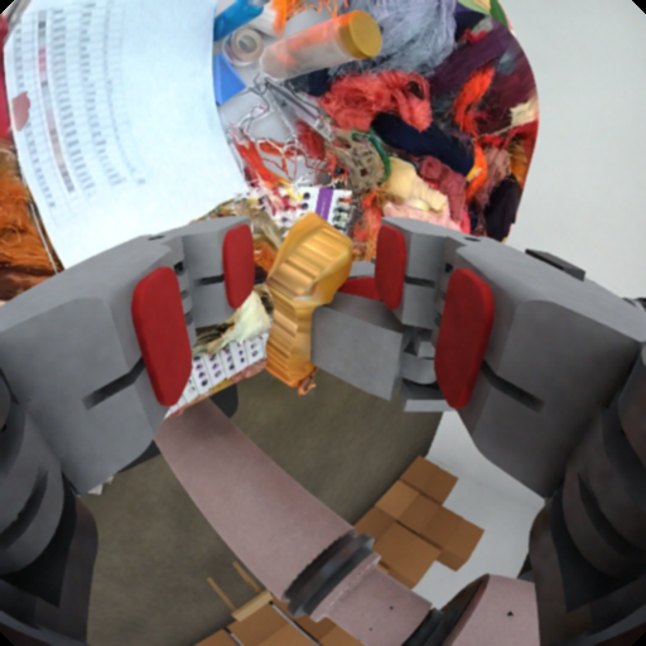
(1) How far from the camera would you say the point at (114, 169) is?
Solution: 21.6cm.
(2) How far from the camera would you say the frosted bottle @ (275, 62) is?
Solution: 27.0cm.
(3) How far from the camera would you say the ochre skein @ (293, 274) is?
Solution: 11.6cm.
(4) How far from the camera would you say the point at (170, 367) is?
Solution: 6.4cm.
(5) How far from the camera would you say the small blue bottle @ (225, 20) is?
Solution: 19.5cm.
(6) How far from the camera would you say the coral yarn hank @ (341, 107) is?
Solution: 38.0cm.
